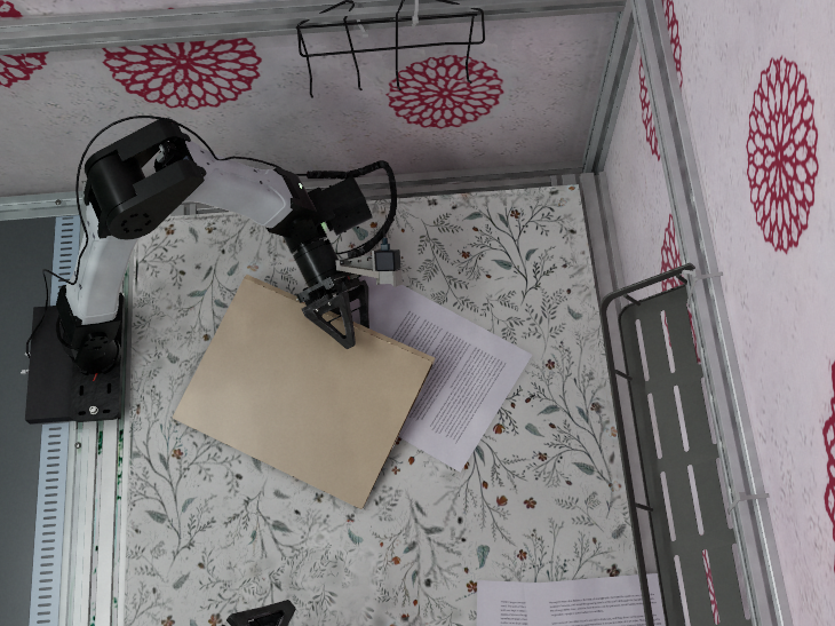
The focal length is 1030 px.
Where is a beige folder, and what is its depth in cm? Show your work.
Pixel: (356, 402)
Opposite edges: (210, 343), (399, 434)
Span in the image = √((399 - 210)² + (434 - 343)²) = 210 px
Real span ≈ 31.1 cm
Depth = focal length × real span / span in the image = 1030 × 31.1 / 210 = 152.5 cm
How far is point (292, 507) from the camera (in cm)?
144.2
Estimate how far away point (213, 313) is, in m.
1.559
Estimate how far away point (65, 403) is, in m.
1.487
